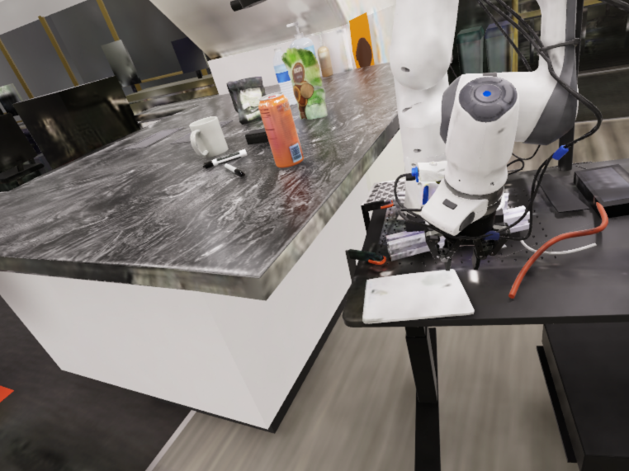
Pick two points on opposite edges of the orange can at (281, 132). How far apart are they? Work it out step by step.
Actual span ≈ 16.4 cm
Edges: (270, 94), (292, 167)
Span in pixels = √((292 − 270)² + (167 − 94)²) = 76 px
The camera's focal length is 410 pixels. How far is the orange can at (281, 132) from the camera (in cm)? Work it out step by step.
Depth = focal length × actual span ÷ span in pixels = 410 × 16.4 ÷ 76 = 88.5 cm
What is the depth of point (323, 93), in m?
1.236
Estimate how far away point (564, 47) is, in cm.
53.4
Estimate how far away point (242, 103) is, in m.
1.447
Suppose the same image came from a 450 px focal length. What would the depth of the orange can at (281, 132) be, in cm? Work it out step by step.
Depth = focal length × actual span ÷ span in pixels = 450 × 16.4 ÷ 76 = 97.1 cm
